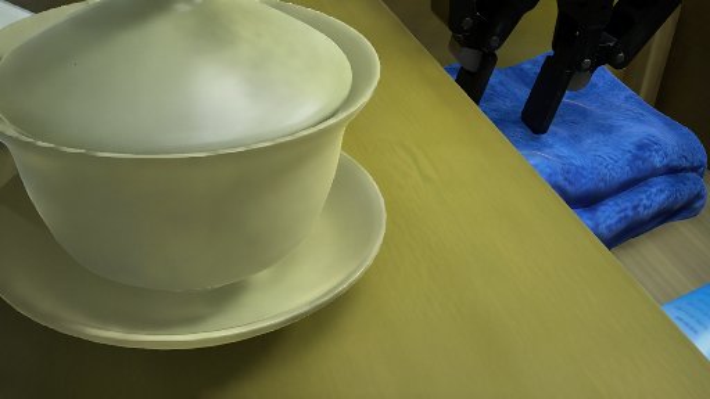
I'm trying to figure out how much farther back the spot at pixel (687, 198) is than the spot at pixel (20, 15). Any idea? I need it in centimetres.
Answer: 20.6
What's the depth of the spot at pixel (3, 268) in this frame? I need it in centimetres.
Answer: 18.6
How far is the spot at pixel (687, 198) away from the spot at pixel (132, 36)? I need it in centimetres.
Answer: 39.5
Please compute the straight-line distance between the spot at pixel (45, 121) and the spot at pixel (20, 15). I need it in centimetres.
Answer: 13.2
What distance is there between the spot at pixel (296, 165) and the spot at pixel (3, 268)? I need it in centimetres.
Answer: 7.5
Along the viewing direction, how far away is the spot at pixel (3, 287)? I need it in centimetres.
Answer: 17.7
